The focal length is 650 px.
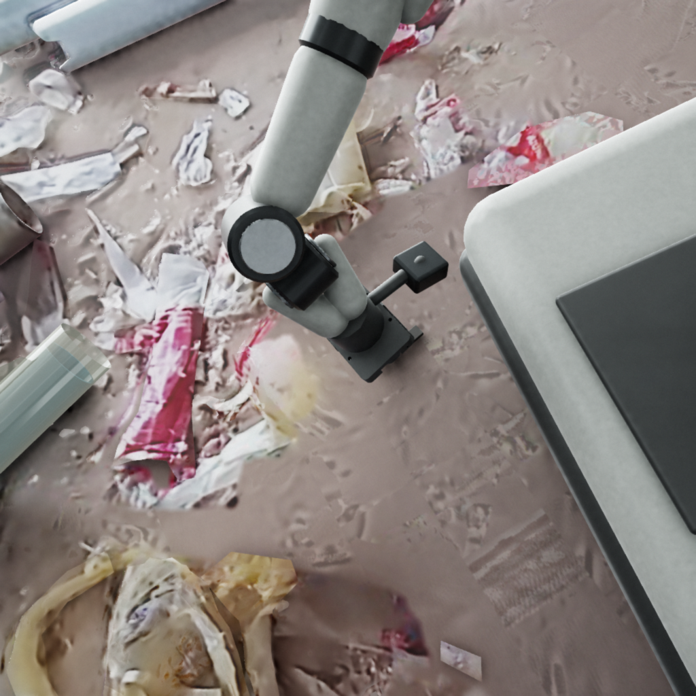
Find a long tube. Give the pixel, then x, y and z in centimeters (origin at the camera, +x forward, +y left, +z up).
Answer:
[47, 393], at (79.8, 37.2, -5.6)

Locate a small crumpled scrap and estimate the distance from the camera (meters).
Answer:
(56, 92), 1.111 meters

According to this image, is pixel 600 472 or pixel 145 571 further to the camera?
pixel 145 571

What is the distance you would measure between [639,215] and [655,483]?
0.720 ft

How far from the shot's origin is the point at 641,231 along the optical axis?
0.52m

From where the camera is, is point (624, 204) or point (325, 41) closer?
point (325, 41)

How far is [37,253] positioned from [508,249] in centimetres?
76.2

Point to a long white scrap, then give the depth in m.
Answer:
(31, 181), 1.006 m

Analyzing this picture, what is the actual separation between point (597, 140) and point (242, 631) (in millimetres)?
674

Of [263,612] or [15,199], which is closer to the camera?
[263,612]

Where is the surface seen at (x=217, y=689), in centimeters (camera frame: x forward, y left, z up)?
(65.5, 13.3, -34.6)

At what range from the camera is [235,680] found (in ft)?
2.08

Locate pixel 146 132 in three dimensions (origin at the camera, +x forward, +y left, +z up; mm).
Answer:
(1027, 320, 343)

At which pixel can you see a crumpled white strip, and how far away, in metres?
(195, 164), 0.964 metres

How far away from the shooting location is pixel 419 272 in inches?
25.09

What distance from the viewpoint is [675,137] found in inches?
21.50

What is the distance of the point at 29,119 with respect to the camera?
3.499 feet

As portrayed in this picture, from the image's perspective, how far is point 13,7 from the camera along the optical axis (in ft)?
3.67

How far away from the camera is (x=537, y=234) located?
0.55 metres

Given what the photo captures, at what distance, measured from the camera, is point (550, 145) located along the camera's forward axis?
78.0 centimetres

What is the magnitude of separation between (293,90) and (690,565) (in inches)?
17.15
